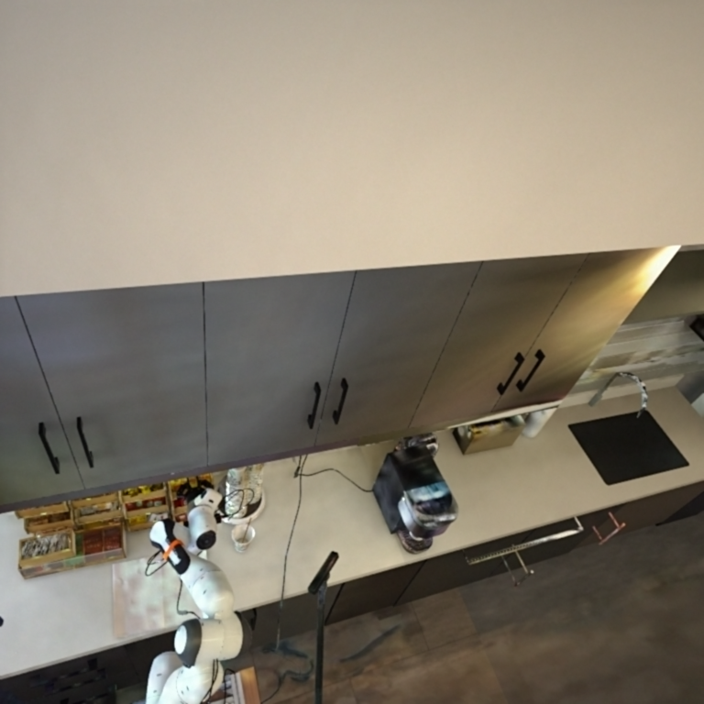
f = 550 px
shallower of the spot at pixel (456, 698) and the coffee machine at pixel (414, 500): the coffee machine at pixel (414, 500)
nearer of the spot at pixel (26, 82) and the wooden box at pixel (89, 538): the spot at pixel (26, 82)
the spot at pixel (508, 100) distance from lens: 3 feet
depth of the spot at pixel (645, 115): 4 feet
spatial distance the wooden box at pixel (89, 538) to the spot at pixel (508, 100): 7 feet
